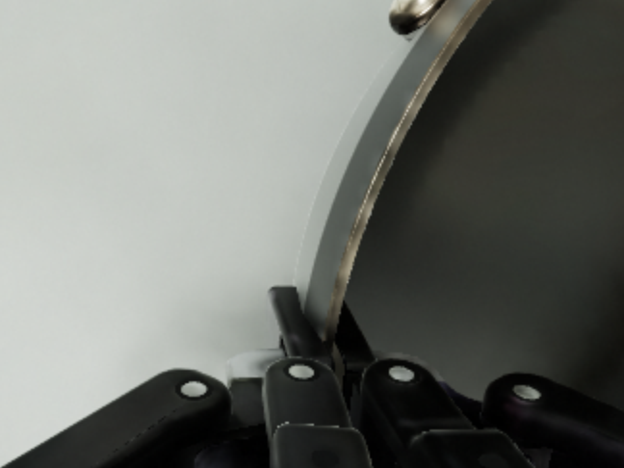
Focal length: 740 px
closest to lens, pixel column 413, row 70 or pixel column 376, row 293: pixel column 413, row 70
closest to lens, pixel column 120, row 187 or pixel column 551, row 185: pixel column 120, row 187
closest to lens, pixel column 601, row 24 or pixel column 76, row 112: pixel column 76, row 112
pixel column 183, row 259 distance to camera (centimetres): 20.4
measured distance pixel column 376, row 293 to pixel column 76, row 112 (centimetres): 8.9
